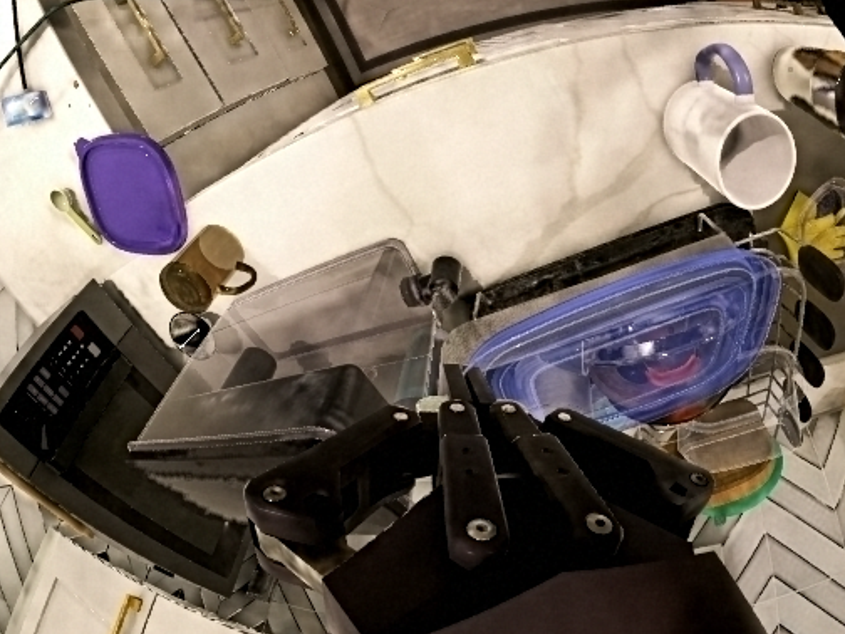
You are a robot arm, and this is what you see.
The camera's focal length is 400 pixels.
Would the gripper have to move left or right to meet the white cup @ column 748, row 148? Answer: From what I can see, right.
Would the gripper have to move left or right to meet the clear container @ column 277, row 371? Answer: From what I can see, left.
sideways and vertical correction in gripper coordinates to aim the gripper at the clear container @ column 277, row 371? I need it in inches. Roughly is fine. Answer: It's 5 in to the left and 2 in down in the gripper's frame.
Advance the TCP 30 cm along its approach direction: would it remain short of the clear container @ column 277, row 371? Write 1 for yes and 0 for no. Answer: 0
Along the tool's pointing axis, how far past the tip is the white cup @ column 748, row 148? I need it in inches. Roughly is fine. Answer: The white cup @ column 748, row 148: 4 in.
